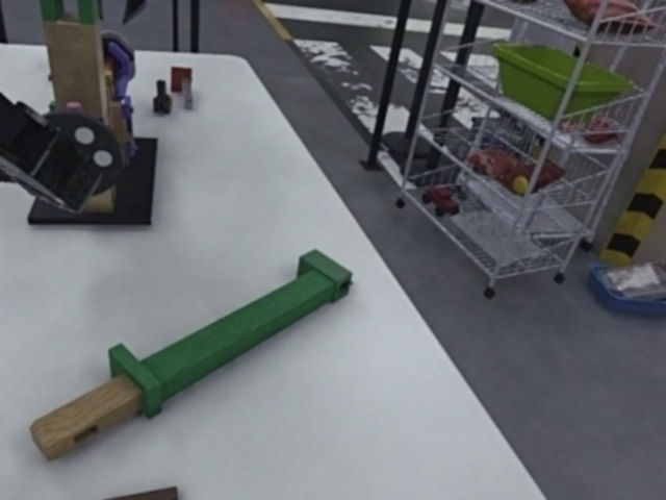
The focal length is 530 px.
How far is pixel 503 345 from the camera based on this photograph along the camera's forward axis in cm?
175.3

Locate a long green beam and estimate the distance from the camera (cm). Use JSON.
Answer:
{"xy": [188, 363], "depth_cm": 43.3}

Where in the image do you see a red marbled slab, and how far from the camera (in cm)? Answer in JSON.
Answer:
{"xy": [493, 167], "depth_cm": 183.2}

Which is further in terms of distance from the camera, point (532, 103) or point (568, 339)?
point (568, 339)

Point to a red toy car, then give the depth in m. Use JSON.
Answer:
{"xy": [440, 197], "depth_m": 2.131}

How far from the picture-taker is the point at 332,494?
0.390 m

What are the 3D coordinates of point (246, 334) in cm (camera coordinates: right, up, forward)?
(-7.6, -7.4, 46.9)

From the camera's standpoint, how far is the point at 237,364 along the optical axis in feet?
1.567

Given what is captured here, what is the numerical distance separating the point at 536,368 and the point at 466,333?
23.6 cm

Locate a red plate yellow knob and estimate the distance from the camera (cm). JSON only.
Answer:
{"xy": [177, 75], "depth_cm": 97.1}

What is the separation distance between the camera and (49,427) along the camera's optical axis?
0.370 metres

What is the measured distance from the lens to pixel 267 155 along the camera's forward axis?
83.2cm

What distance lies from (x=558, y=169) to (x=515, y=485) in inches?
60.96

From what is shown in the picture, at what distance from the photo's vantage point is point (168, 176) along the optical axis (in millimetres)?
733

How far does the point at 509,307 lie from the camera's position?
1.928 metres

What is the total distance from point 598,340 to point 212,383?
1.745m

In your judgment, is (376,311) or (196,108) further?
(196,108)

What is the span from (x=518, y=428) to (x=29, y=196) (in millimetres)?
1331

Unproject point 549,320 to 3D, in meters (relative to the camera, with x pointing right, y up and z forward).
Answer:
(0.773, -0.250, 1.904)

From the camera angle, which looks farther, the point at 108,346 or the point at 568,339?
the point at 568,339

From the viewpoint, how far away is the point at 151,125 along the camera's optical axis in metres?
0.860
